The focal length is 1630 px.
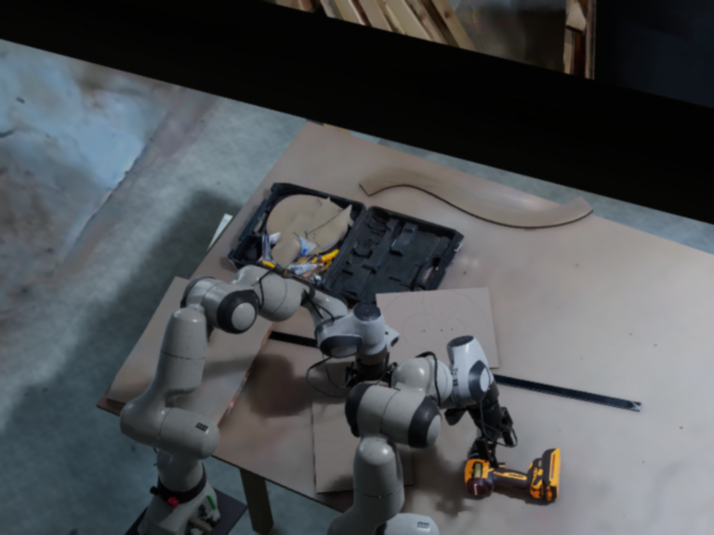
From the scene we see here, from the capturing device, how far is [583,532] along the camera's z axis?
162.29 inches

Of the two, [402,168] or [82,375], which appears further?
[82,375]

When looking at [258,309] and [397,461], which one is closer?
[397,461]

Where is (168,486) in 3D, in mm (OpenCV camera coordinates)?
(-470, 546, 4072)

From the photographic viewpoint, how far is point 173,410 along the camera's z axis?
3945mm

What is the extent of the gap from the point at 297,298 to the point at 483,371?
505mm

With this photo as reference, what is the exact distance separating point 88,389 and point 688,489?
217.4 cm

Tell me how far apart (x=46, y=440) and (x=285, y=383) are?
3.950 ft

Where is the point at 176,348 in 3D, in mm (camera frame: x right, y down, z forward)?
(-430, 193, 3881)

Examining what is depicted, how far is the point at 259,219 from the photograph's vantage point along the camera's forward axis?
15.911 ft

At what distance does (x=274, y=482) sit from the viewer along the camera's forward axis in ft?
14.071

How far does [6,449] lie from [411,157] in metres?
1.627

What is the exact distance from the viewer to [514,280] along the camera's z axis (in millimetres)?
4675

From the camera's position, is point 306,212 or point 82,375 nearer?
point 306,212

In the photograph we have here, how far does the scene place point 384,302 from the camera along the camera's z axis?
4568 millimetres

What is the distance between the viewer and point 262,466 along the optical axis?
14.169 ft

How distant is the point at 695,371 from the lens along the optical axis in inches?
174.07
